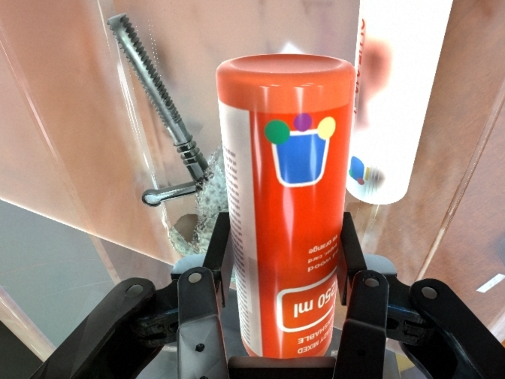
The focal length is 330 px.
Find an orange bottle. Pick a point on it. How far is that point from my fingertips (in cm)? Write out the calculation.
Where the fingertips would meet: at (286, 226), depth ≈ 16.0 cm
Orange bottle: at (294, 129), depth ≈ 10.2 cm
Forward = object depth - fingertip depth = 10.2 - 16.0 = -5.8 cm
Right of the fingertips ≈ 0.3 cm
Down from the fingertips ≈ -3.9 cm
Distance = √(forward² + right² + down²) = √((-5.8)² + 0.3² + (-3.9)²) = 7.0 cm
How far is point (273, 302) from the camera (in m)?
0.137
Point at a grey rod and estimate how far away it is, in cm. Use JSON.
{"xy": [193, 154], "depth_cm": 25.4}
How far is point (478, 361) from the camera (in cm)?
8.8
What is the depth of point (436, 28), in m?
0.167
